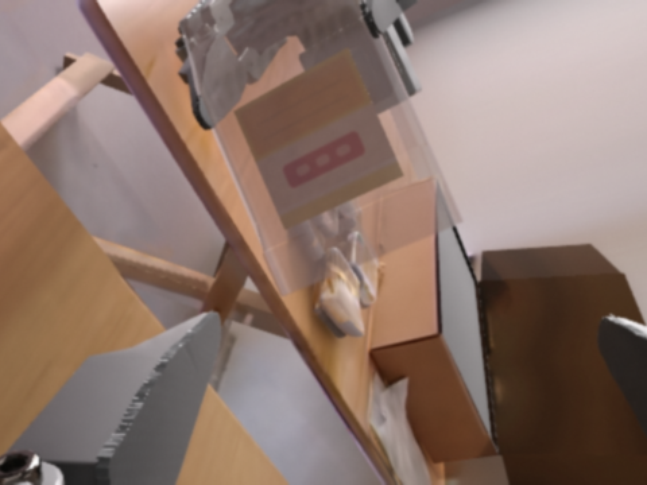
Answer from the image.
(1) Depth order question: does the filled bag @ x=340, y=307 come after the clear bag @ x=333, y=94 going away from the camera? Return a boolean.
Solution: True
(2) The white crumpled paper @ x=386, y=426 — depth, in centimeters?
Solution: The camera is 66.1cm from the white crumpled paper @ x=386, y=426.
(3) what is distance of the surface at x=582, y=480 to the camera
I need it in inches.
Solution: Looks like 30.0in.
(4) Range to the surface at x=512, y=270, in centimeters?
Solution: Close to 109.2cm.
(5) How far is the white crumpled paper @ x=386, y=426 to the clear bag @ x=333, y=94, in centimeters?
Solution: ~54.2cm
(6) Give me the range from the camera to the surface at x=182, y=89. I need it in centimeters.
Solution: About 47.5cm from the camera.
